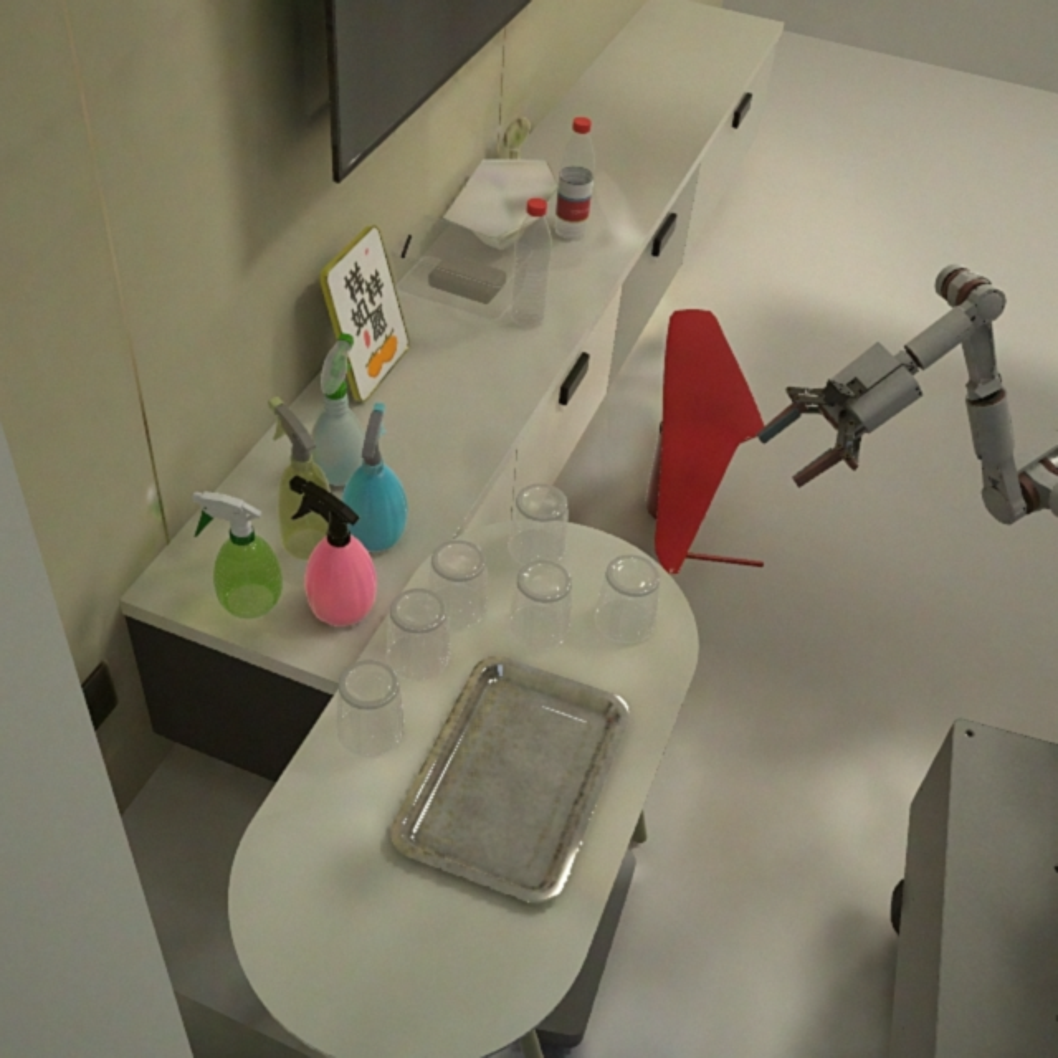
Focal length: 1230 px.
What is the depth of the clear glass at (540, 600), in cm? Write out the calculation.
True size ~ 11.5 cm
Edges: (540, 560), (540, 649)
Size in the image = 649 - 560 = 89 px
Distance = focal length * true size / size in the image = 1230 * 11.5 / 89 = 158.9 cm
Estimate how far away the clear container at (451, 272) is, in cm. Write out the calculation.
True size ~ 14.9 cm
Edges: (441, 305), (466, 228)
Size in the image = sqrt((466 - 441)**2 + (305 - 228)**2) = 81 px
Distance = focal length * true size / size in the image = 1230 * 14.9 / 81 = 226.3 cm
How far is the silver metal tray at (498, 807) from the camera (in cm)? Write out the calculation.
True size ~ 20.4 cm
Edges: (433, 745), (594, 808)
Size in the image = sqrt((594 - 433)**2 + (808 - 745)**2) = 173 px
Distance = focal length * true size / size in the image = 1230 * 20.4 / 173 = 145.0 cm
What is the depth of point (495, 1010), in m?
1.26
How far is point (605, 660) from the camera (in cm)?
159.2
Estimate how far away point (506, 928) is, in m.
1.32
